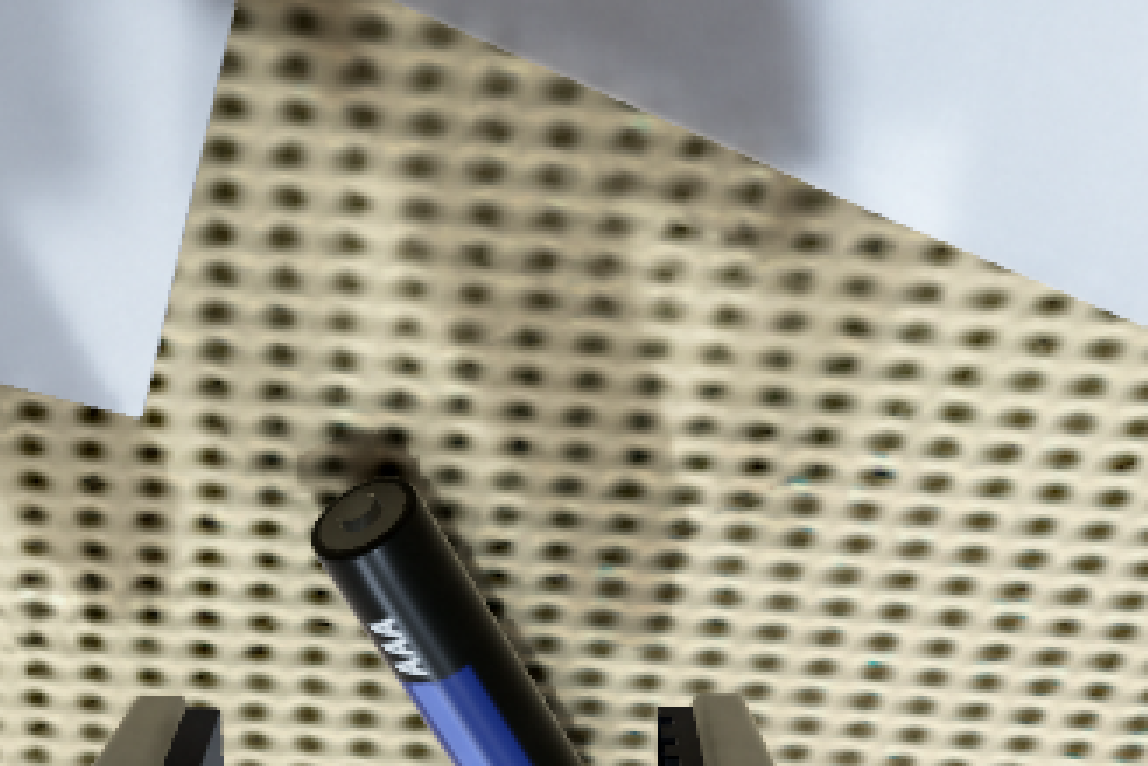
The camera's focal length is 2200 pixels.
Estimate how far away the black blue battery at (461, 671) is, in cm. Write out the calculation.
Real size ≈ 1.1 cm
Opposite edges: (413, 703), (510, 641)
Size in the image = sqrt((510 - 413)^2 + (703 - 641)^2) = 115 px
Depth = focal length * real size / size in the image = 2200 * 1.1 / 115 = 21.0 cm
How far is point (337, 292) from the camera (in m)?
0.18
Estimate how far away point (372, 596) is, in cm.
19.1
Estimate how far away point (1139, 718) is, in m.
0.21
